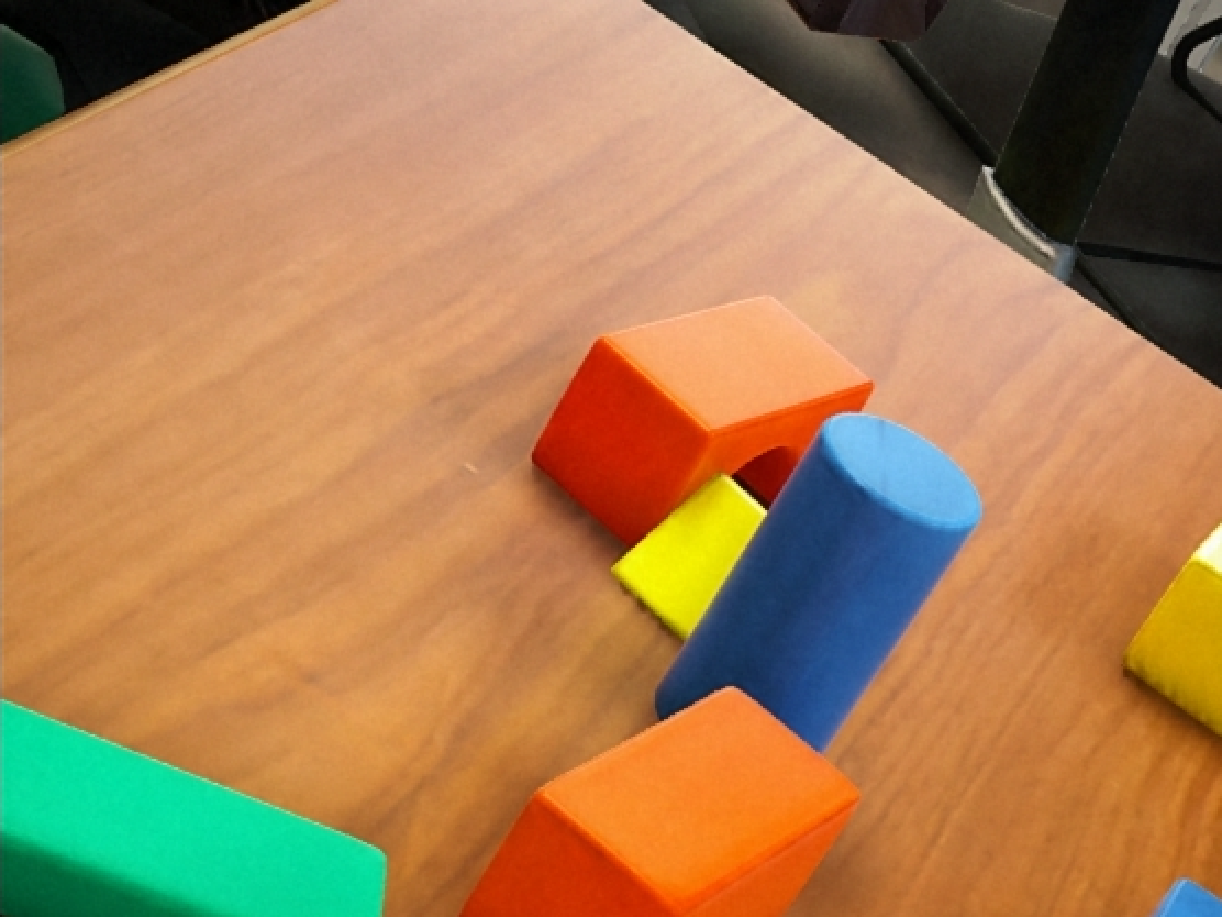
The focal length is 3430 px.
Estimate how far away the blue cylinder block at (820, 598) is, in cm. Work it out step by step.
Real span ≈ 3.0 cm
Edges: (743, 550), (896, 646)
Apparent span = √((896 − 743)² + (646 − 550)²) = 181 px
Depth = focal length × real span / apparent span = 3430 × 3.0 / 181 = 56.9 cm
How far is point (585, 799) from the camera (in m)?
0.499
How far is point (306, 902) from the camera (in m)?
0.474
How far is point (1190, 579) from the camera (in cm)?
66.8
